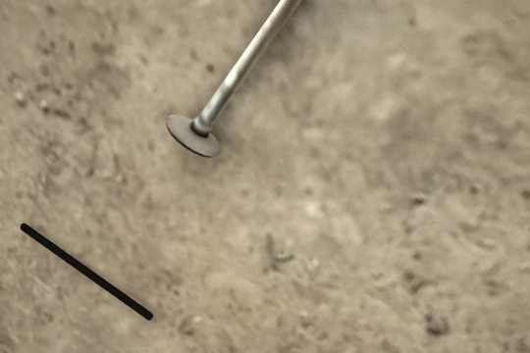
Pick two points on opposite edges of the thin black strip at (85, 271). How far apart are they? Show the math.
Physical size ≈ 12.3 cm
Endpoints: (20, 225), (152, 318)
Apparent size = √((152 - 20)² + (318 - 225)²) = 161 px
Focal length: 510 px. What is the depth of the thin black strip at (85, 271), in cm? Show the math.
Depth = focal length × physical size / apparent size = 510 × 12.3 / 161 = 39.0 cm
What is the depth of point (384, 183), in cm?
28.2
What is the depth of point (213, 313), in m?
0.347
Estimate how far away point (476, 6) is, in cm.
24.3
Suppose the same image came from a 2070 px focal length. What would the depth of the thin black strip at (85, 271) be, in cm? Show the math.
Depth = focal length × physical size / apparent size = 2070 × 12.3 / 161 = 158.1 cm
